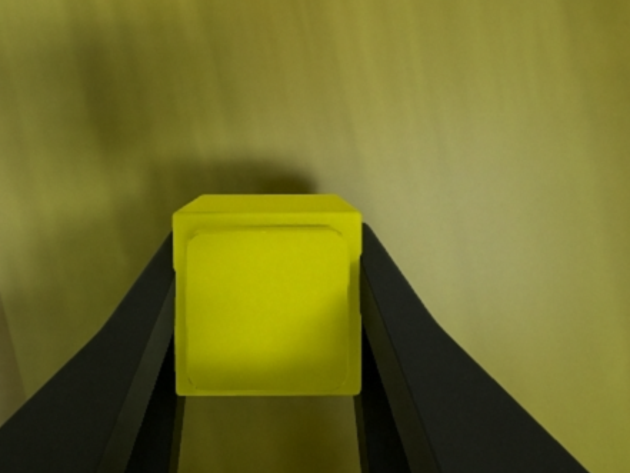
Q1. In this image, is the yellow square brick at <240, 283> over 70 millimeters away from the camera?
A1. Yes

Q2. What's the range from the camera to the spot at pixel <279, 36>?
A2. 150 millimeters, roughly.

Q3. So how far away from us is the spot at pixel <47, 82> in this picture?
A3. The depth is 147 millimeters.

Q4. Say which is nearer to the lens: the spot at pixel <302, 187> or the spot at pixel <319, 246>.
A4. The spot at pixel <319, 246> is in front.

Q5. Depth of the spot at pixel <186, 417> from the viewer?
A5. That's 162 millimeters.

